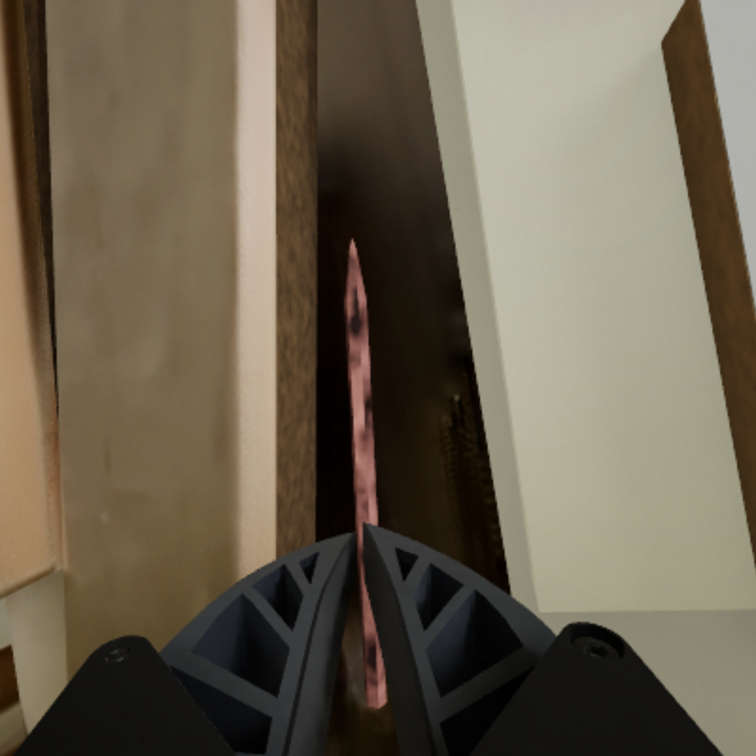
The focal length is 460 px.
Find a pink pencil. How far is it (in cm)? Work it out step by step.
Position in the image: (354, 377)
Opposite edges: (352, 238), (376, 708)
Apparent size = sqrt((376 - 352)^2 + (708 - 238)^2) = 471 px
Actual size: about 15.0 cm
Depth = focal length * actual size / apparent size = 460 * 15.0 / 471 = 14.6 cm
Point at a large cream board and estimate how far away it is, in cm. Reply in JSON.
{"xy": [552, 222], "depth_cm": 10.4}
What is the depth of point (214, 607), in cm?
7.6
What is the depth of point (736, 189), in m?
0.08
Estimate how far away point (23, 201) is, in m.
0.12
